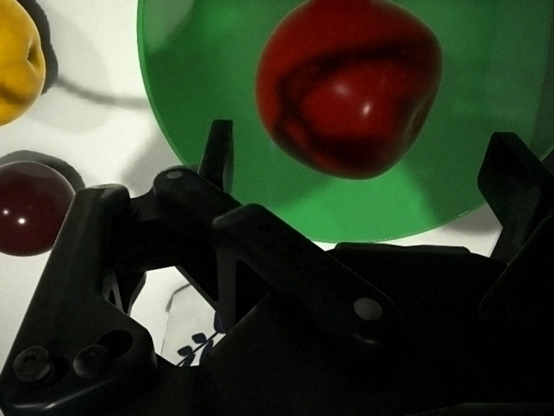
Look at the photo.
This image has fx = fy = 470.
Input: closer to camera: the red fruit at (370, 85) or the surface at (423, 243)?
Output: the red fruit at (370, 85)
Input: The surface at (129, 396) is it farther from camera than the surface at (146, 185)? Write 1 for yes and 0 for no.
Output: 0
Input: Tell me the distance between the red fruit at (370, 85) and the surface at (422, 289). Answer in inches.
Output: about 4in
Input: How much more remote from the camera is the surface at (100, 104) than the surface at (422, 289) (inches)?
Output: about 6in
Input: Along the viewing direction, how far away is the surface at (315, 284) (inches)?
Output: about 3in
